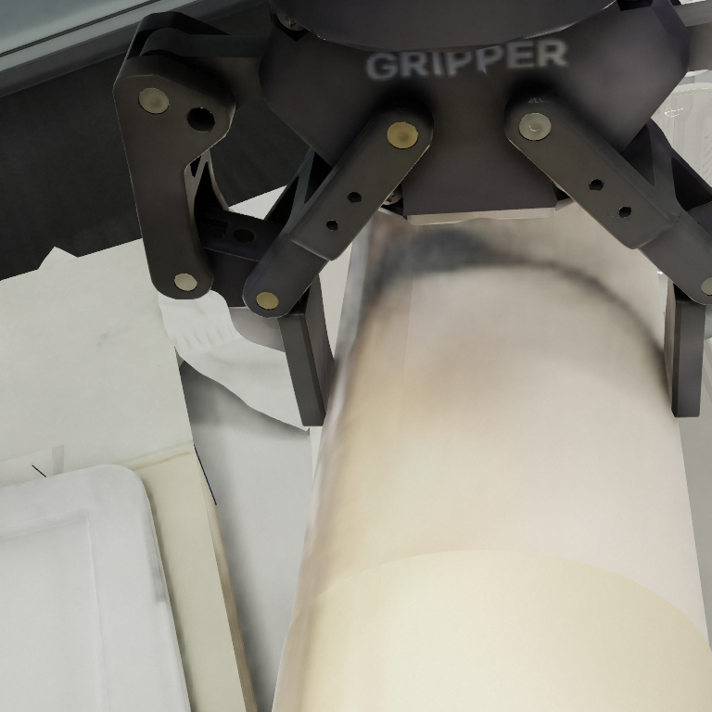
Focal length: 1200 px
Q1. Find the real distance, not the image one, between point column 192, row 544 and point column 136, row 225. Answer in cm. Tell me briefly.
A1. Roughly 157.9 centimeters.

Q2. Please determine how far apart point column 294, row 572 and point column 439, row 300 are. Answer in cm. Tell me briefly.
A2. Somewhere around 26.9 centimeters.

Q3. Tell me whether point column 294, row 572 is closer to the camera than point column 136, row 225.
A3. yes

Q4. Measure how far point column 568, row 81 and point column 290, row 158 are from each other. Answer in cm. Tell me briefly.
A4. Best guess: 188.5 centimeters.

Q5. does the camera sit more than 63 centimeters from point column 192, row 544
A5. no

